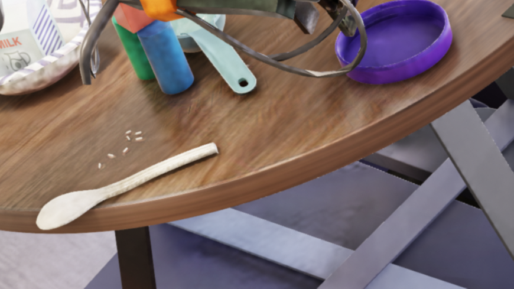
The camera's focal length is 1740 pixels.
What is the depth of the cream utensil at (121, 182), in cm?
135.3
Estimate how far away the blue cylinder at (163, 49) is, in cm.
146.2
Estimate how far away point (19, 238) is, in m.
2.548
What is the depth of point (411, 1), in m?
1.411
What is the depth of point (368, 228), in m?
1.922
